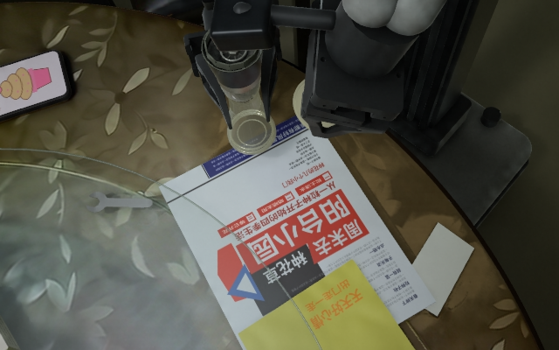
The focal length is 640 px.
How much distance separates the camera from the white sheet located at x=444, y=250? Tell me briefly.
Answer:
Somewhere near 0.738 metres.
How far back from the lens is the phone located at x=31, y=84? Answer in a sentence.
Answer:
It's 0.846 metres away.
does the silver wrench located at x=148, y=203 exceed 0.39 metres in distance from the camera
Write 1 for yes and 0 for no.
Answer:
1
